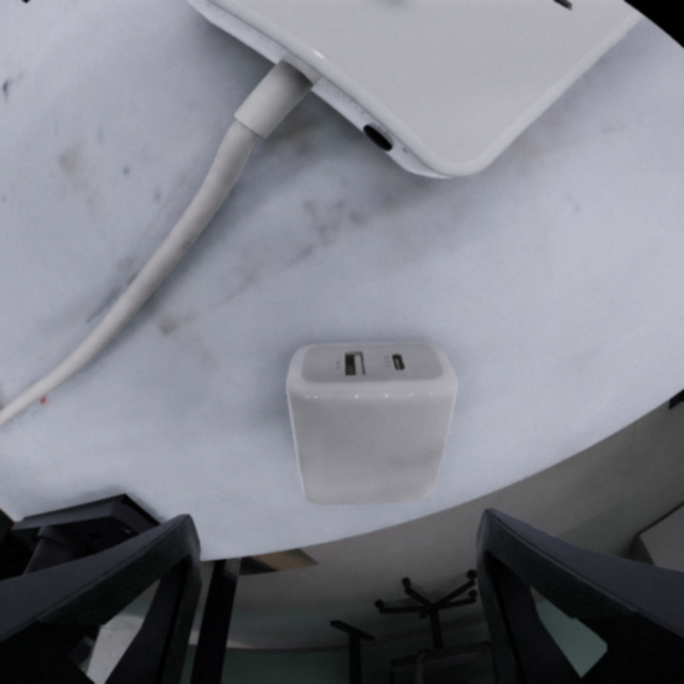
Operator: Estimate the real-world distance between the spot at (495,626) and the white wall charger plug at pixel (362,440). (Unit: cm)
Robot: around 6.4 cm
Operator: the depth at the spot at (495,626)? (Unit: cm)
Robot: around 6.3 cm
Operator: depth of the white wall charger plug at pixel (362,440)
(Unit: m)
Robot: around 0.095 m
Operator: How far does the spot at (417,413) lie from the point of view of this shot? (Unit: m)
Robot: around 0.091 m
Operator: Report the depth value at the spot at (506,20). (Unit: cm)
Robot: around 4.4 cm
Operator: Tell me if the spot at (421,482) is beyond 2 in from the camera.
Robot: yes
